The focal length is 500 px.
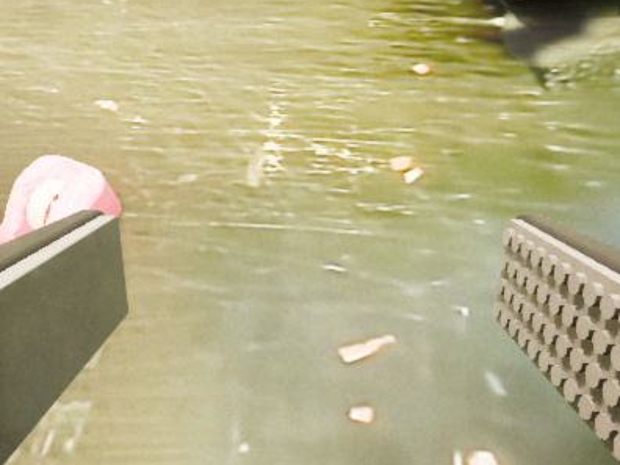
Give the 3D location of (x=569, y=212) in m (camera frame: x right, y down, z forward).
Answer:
(0.202, -0.015, 0.398)

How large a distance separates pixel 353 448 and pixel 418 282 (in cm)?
12.6

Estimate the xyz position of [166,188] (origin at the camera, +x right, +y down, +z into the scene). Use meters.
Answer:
(-0.116, -0.034, 0.406)

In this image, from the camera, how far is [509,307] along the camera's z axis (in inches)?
3.66

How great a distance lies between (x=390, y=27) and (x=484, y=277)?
289 millimetres

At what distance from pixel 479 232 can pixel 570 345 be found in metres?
0.329

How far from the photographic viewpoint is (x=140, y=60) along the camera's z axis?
0.492m

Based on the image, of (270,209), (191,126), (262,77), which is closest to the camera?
(270,209)

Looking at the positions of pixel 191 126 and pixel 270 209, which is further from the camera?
pixel 191 126

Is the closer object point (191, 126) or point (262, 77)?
point (191, 126)

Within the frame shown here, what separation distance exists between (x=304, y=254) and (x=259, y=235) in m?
0.038

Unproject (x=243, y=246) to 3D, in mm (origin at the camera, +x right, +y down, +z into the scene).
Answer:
(-50, 12, 377)

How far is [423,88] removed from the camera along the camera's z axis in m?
0.474

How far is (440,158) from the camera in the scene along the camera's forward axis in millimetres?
427

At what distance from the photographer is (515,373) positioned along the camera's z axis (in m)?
0.325

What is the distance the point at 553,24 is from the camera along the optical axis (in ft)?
1.729

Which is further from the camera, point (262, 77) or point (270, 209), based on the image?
point (262, 77)

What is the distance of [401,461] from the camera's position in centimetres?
29.4

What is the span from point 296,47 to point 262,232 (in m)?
0.217

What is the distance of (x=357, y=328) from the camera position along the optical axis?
1.120 ft

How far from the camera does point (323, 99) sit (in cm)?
46.5

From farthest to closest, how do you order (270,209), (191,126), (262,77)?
1. (262,77)
2. (191,126)
3. (270,209)

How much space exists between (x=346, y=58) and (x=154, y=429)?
371 mm
